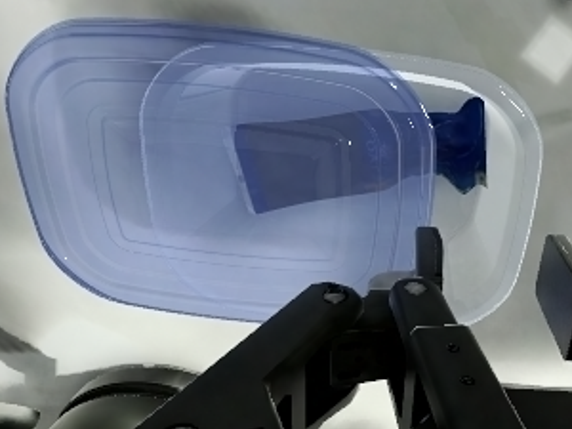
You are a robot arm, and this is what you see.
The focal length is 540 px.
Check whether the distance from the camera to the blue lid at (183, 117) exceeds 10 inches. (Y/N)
N.
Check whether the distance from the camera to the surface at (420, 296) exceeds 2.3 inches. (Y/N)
Y.
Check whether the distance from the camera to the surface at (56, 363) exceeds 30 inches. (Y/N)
N.
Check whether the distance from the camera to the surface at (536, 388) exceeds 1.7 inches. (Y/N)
Y.
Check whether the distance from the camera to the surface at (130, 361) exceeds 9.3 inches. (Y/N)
Y.
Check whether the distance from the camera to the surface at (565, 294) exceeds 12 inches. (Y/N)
N.
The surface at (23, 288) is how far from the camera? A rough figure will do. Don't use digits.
Fourteen inches.
